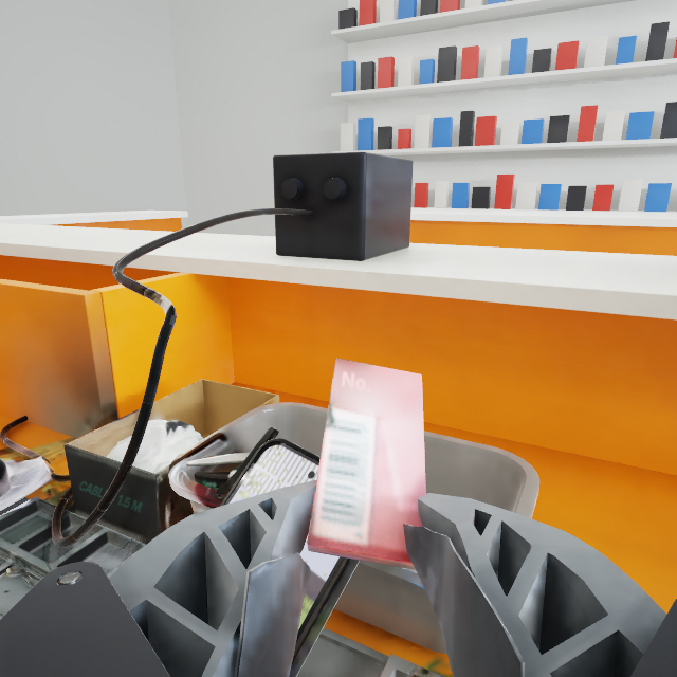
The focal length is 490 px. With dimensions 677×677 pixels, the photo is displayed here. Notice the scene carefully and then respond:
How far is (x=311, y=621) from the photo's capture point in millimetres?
195

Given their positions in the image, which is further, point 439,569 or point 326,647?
point 326,647

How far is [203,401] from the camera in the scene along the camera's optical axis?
0.497 meters

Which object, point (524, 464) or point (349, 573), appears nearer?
point (349, 573)

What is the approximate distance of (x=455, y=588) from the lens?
78mm

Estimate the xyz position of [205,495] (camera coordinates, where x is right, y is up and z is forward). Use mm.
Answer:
(-80, -94, 296)

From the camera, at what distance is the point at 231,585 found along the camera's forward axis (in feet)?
0.240

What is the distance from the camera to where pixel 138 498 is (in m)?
0.341

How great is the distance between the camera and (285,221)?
0.538 meters

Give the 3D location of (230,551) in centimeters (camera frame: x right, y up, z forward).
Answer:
(-1.7, -3.4, 7.9)

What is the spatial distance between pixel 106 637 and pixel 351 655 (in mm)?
257

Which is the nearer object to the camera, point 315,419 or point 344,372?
point 344,372

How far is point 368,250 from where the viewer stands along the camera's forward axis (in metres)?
0.517

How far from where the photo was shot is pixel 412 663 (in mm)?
253

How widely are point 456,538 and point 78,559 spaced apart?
32.8cm

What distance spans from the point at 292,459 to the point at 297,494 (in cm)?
14.1

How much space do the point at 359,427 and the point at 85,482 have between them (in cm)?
31.8

